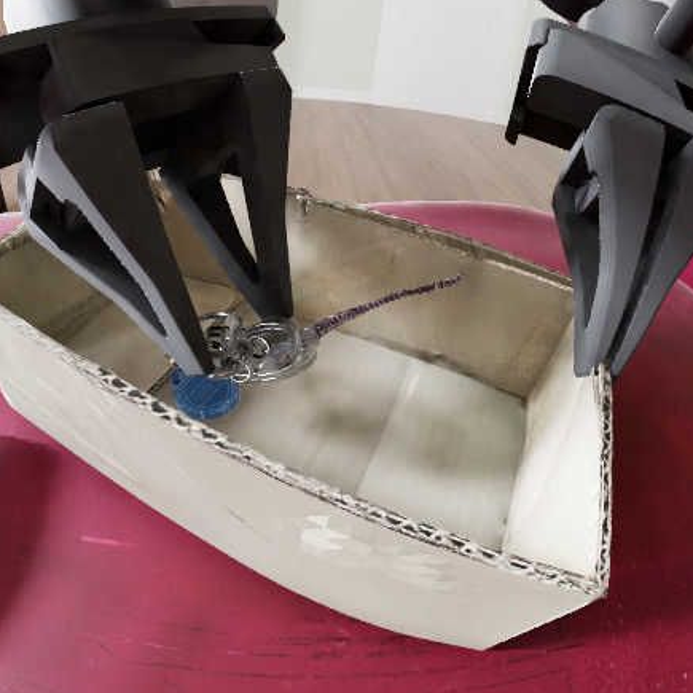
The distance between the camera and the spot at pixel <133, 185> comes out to 90 millimetres.
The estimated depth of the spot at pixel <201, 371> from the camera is 122 millimetres.
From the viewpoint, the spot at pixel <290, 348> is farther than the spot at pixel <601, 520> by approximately 46 millimetres.
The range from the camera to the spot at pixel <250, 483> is 87 millimetres.
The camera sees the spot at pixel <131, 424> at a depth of 95 millimetres.
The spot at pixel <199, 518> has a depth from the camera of 117 millimetres.
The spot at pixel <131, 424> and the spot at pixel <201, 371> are 31 millimetres apart.
